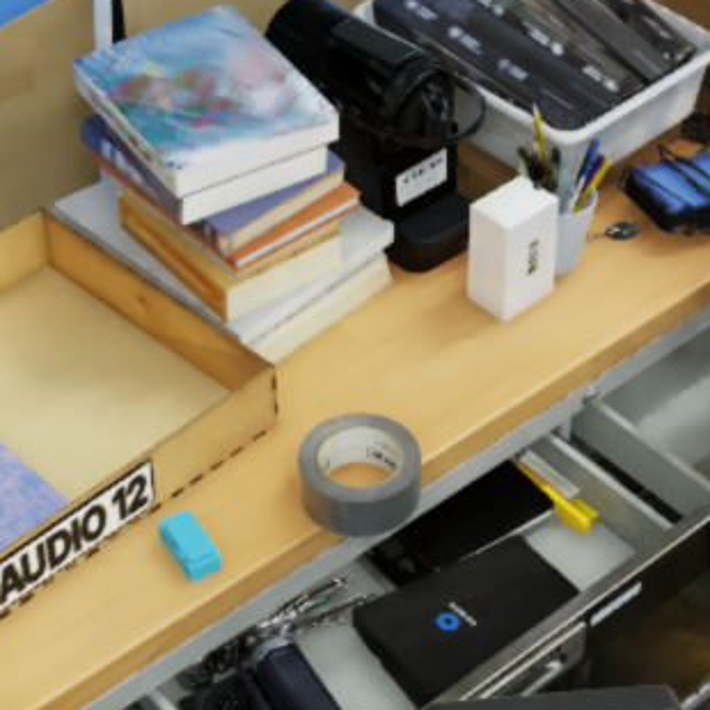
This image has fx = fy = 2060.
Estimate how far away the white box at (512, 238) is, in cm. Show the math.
Actual span: about 14.3 cm
Edge pixels: (510, 317), (515, 178)
Apparent span = sqrt((515 - 510)^2 + (317 - 178)^2) = 139 px
Distance = focal length * actual span / apparent span = 2060 * 14.3 / 139 = 211.9 cm
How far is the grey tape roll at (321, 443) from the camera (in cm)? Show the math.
Actual span: about 11.2 cm
Edge pixels: (297, 475), (420, 475)
Apparent span = 420 - 297 = 123 px
Distance = focal length * actual span / apparent span = 2060 * 11.2 / 123 = 187.6 cm
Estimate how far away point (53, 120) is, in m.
2.512
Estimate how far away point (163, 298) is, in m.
2.038
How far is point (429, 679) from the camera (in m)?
1.901
